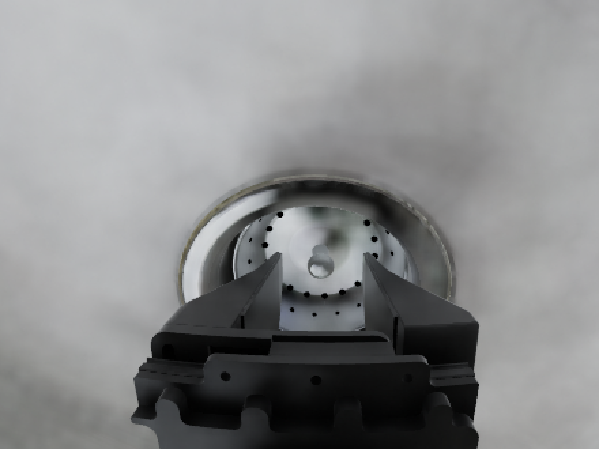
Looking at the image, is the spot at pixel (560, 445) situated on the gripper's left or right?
right
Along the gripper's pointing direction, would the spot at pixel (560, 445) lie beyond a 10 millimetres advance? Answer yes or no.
yes
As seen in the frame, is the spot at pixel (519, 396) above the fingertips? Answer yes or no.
no
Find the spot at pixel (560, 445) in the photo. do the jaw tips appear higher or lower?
higher
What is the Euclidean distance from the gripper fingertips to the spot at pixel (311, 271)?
around 12 millimetres
